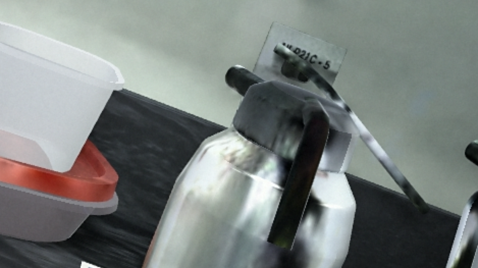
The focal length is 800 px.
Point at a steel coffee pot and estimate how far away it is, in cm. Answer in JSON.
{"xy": [296, 219], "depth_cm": 47.6}
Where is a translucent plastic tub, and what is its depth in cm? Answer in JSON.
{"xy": [47, 89], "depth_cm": 52.9}
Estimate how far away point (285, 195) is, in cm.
48.0
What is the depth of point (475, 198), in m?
0.54
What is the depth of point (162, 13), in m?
0.68
